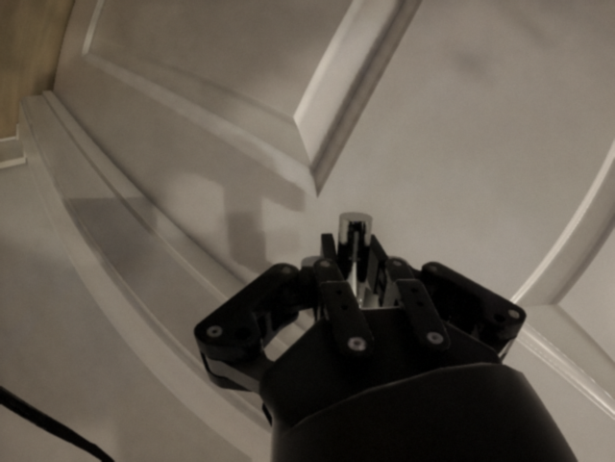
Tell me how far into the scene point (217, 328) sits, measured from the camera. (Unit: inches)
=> Maybe 3 in.
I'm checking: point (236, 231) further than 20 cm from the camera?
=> yes
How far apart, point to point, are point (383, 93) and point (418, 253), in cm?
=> They're about 12 cm apart.
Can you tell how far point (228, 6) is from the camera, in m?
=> 0.20 m from the camera.
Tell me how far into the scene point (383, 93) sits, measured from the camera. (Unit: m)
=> It's 0.17 m away.
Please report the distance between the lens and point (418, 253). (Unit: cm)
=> 19 cm or so.
